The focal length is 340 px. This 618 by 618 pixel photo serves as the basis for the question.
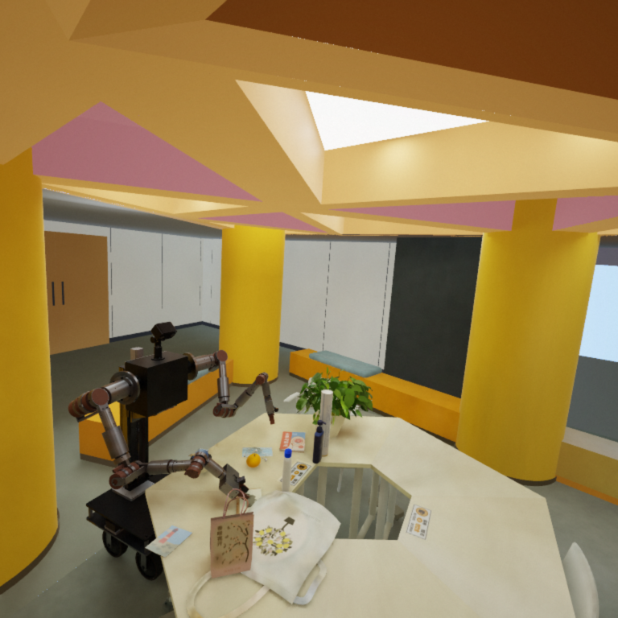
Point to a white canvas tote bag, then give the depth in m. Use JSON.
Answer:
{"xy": [287, 537], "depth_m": 1.406}

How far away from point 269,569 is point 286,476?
0.432 meters

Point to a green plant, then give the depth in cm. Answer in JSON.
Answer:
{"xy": [356, 388], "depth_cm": 218.9}

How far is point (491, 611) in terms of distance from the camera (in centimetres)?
115.8

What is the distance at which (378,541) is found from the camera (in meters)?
1.424

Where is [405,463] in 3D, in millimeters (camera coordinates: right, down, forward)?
(566, 904, 1992)

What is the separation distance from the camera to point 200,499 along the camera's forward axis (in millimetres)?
1599

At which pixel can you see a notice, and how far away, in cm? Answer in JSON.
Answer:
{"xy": [416, 529], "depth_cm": 150.2}

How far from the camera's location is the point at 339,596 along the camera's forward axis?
1.177 meters

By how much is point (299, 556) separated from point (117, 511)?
1290 millimetres

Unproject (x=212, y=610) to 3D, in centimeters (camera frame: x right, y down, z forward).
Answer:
(-31.4, 97.5, 110.5)

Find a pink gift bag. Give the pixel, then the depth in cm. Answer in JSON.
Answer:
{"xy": [230, 533], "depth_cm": 123.0}

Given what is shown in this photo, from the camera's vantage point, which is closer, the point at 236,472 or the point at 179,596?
the point at 179,596

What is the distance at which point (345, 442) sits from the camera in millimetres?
2179

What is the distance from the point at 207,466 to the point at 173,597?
0.470 meters

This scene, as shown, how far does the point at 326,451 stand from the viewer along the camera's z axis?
2.008 metres

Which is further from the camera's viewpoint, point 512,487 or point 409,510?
point 512,487

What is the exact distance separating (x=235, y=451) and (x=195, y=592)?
869 mm

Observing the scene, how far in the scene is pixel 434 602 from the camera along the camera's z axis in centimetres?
117.9

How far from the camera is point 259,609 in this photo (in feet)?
3.665

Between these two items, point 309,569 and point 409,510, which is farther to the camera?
point 409,510
